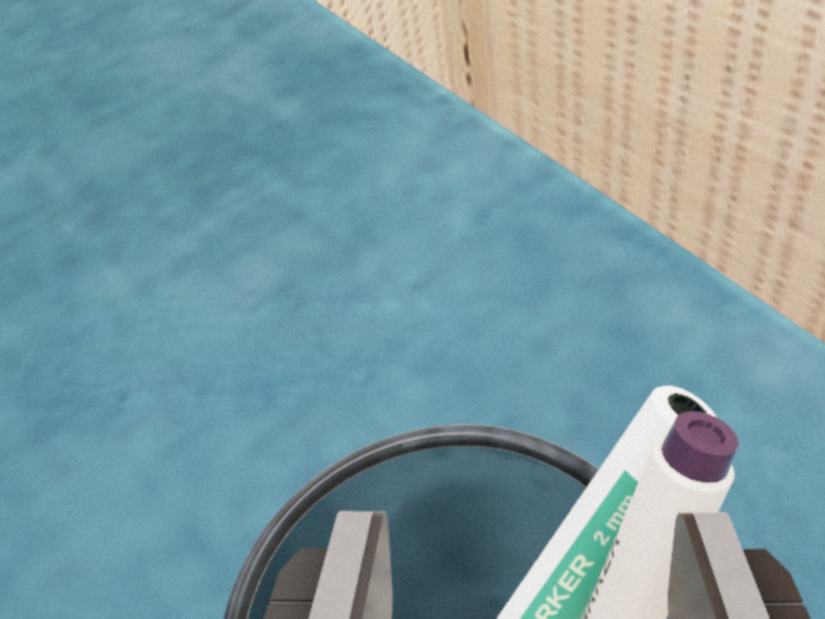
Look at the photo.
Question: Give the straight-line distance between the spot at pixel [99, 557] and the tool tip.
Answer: 21.2 centimeters

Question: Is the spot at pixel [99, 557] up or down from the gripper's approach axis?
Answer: down

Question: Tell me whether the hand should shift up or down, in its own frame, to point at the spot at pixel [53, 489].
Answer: down

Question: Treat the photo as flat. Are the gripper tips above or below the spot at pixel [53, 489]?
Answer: below

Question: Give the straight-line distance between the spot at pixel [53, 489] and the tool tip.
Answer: 23.9 centimeters

